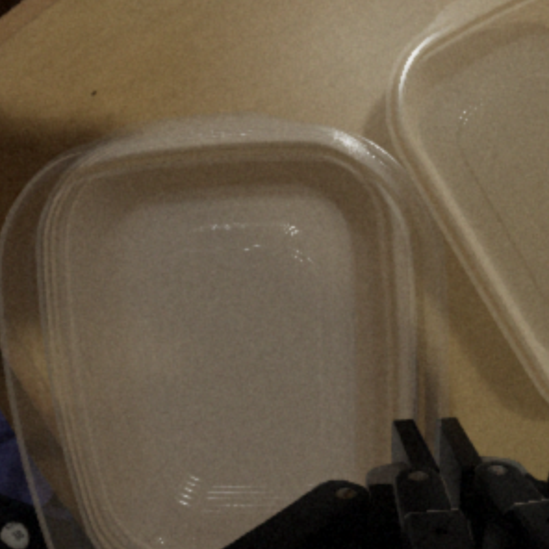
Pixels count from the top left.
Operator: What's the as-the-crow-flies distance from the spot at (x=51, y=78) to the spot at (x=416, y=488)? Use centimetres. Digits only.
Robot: 27.6
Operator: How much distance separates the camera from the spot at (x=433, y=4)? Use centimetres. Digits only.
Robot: 25.0
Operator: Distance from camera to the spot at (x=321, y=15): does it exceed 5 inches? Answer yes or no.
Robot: yes
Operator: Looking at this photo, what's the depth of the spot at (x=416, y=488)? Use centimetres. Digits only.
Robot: 11.0
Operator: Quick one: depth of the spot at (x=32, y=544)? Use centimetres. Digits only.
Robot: 50.0
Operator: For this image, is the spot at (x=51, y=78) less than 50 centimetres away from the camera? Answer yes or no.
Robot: yes
